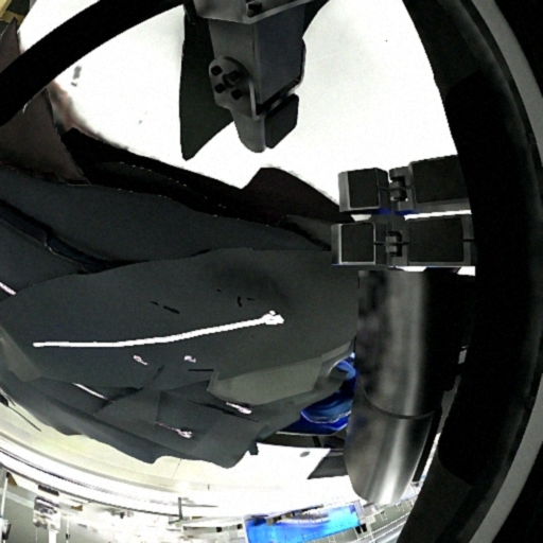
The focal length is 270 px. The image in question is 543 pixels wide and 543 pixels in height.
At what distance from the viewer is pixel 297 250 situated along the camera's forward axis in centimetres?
24.0

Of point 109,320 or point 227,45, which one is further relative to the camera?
point 109,320

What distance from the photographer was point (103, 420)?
230 mm

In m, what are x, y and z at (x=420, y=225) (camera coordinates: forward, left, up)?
(0.116, -0.073, 0.023)

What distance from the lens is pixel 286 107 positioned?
0.097 metres

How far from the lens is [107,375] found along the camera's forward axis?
199 millimetres

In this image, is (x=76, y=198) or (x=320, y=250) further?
(x=320, y=250)

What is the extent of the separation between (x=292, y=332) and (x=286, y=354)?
28 mm

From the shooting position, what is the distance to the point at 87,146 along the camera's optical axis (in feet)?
0.563

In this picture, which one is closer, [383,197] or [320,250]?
[383,197]

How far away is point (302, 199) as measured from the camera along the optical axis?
23.8 centimetres

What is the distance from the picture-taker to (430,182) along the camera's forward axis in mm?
108

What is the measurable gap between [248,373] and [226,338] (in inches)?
2.32

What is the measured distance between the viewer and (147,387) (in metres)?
0.213

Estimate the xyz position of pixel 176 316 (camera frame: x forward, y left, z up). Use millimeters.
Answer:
(200, 75, -36)

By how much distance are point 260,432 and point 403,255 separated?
0.320m

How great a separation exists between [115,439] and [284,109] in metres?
0.389

